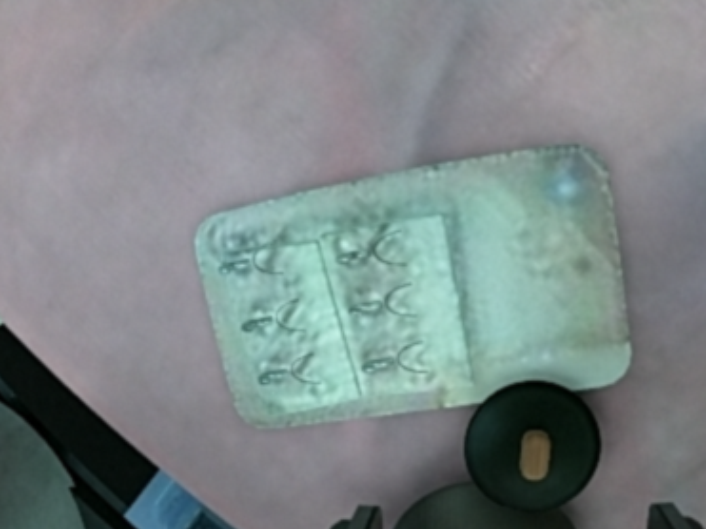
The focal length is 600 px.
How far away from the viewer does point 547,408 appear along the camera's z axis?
0.766 ft

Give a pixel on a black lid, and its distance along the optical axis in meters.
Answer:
[529, 438], 0.225 meters

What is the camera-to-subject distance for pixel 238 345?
27.0 cm

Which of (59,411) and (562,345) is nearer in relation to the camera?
(562,345)

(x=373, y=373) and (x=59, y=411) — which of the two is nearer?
(x=373, y=373)

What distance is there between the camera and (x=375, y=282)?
0.245m

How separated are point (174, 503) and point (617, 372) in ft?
2.262

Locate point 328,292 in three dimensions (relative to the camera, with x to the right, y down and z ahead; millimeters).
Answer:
(-10, 11, 250)

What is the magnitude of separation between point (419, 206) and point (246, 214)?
0.240ft

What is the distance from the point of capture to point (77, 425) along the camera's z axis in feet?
1.105

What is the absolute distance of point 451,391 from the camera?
0.835ft

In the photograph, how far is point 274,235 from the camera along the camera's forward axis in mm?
253

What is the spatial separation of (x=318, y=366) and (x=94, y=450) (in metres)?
0.175

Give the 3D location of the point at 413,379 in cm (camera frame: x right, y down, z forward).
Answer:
(2.6, 4.9, 25.2)

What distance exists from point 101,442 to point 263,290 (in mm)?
175

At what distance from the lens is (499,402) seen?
239 millimetres

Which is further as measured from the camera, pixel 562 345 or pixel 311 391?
pixel 311 391

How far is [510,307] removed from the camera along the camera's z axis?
24.0 cm
